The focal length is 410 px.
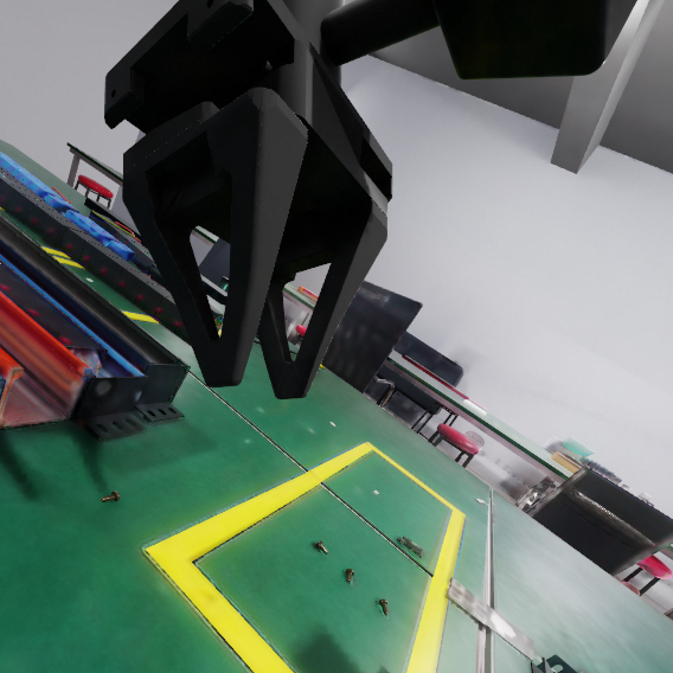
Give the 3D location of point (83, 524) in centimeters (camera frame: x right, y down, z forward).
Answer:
(-14.9, 11.0, 19.4)

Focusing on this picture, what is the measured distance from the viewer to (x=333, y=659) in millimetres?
212

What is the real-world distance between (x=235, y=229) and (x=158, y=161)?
3.7cm

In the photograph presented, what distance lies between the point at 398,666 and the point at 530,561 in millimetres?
486

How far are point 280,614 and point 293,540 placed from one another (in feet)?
0.279

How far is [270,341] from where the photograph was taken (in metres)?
0.180

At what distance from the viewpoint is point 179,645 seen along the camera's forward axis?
0.527 feet

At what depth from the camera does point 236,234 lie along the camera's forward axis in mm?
129

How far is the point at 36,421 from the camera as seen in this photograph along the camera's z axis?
0.250 m

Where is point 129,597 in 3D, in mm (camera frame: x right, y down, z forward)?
(-109, 137, 168)

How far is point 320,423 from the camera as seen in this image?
2.127ft

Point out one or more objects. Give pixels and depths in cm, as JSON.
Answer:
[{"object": "long black strip", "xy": [27, 207], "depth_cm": 70.4}]

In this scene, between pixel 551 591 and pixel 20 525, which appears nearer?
pixel 20 525

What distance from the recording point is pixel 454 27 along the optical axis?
14.8 centimetres

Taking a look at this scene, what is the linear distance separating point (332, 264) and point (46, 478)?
8.30 inches

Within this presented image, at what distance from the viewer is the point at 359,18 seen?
0.161 m
